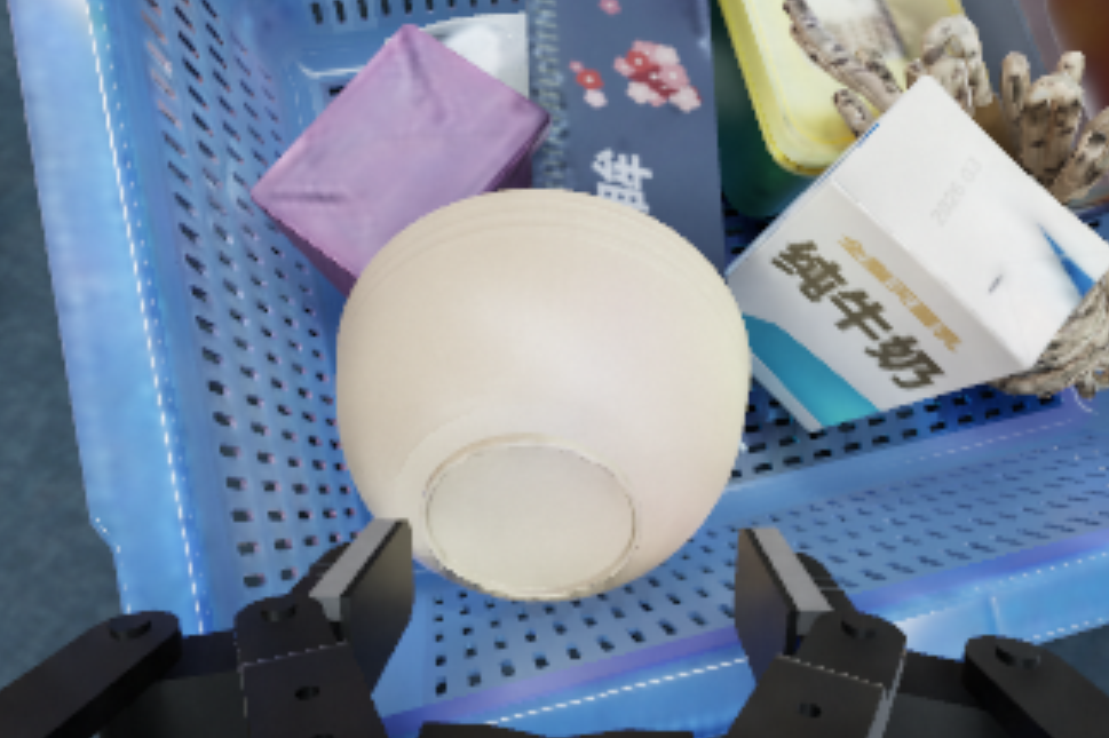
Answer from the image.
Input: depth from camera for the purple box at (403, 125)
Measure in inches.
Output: I'd say 7.7in.
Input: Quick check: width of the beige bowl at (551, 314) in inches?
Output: I'd put it at 3.9in.
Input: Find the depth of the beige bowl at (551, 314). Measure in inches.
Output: About 6.1in from the camera.
